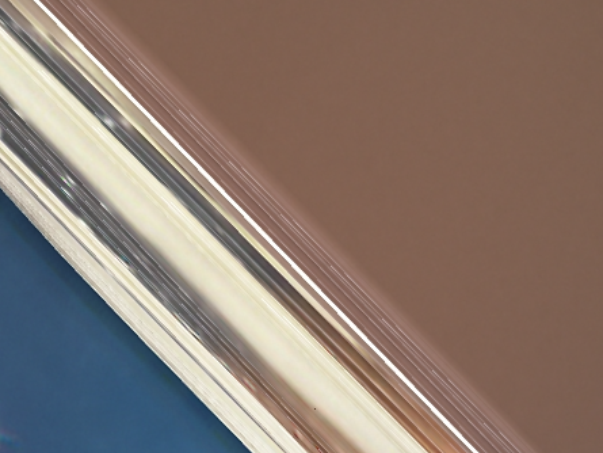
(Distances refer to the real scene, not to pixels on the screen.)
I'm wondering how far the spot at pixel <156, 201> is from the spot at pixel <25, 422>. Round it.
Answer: 0.2 m
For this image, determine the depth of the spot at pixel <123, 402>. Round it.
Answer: 1.5 m
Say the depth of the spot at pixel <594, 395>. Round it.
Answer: 1.1 m
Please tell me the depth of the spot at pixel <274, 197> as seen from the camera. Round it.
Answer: 1.1 m
